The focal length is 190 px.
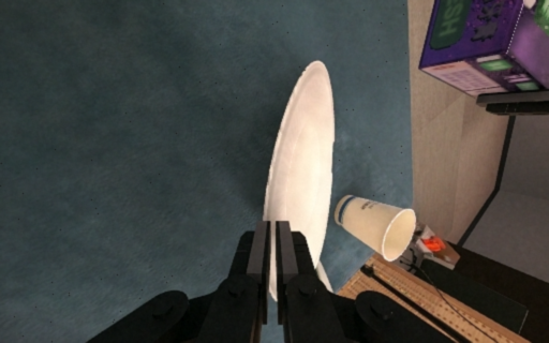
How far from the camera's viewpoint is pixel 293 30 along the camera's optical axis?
0.645 ft

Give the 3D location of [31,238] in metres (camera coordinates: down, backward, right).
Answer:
(0.046, -0.131, -0.165)

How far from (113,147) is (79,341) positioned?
16.5 cm

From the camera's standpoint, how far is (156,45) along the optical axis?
0.14 meters

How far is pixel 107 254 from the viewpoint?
0.16 m

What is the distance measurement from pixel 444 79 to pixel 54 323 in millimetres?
329

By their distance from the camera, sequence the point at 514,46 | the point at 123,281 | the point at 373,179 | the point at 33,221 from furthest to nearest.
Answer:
the point at 373,179, the point at 123,281, the point at 33,221, the point at 514,46

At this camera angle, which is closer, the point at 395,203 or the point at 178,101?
the point at 178,101

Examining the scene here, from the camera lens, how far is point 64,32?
0.12 metres

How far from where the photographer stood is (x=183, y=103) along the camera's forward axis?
160 mm

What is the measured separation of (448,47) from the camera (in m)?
0.10

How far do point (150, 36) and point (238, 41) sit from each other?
69 millimetres

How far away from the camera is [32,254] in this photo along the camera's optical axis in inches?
5.23

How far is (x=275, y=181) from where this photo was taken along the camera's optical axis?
0.10 metres

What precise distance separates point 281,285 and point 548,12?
0.578 feet

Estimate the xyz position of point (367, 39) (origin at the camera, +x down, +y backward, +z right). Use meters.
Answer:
(-0.175, -0.254, 0.123)

